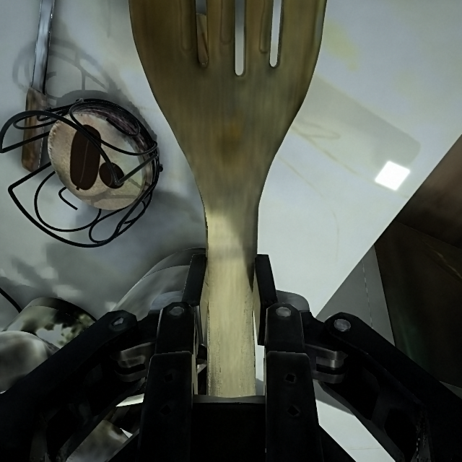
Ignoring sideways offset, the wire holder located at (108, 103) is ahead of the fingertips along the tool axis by 177 millimetres.
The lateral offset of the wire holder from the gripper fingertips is 109 millimetres left.
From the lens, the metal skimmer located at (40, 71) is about 299 millimetres away.
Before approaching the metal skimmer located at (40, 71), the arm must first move 176 millimetres left and 85 millimetres up.
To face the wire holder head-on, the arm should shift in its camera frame up.
